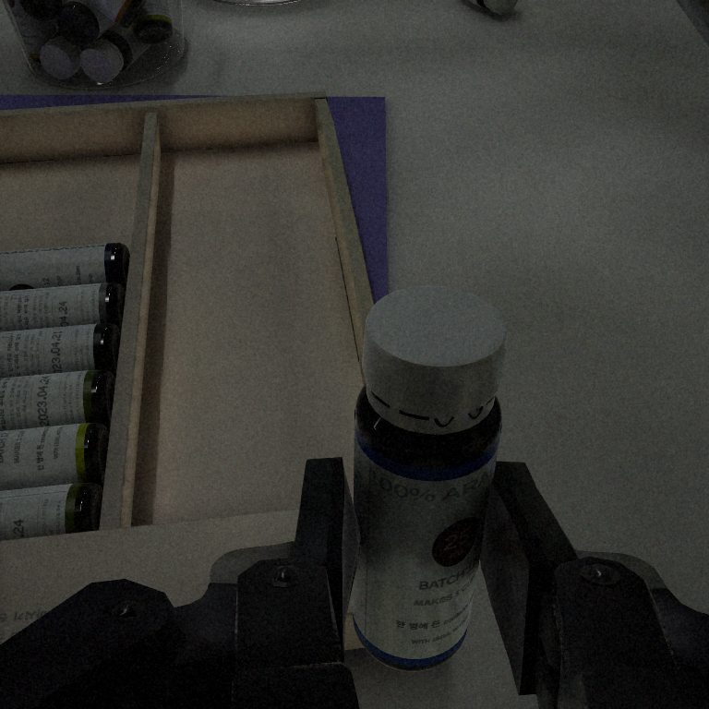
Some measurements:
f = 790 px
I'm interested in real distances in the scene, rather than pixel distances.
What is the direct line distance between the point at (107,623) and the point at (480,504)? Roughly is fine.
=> 6 cm.
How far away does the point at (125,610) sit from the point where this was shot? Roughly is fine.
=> 9 cm.
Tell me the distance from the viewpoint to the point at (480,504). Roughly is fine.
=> 13 cm.
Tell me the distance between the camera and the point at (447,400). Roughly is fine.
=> 11 cm.
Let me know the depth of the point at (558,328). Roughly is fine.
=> 33 cm.
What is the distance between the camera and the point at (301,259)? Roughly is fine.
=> 36 cm.
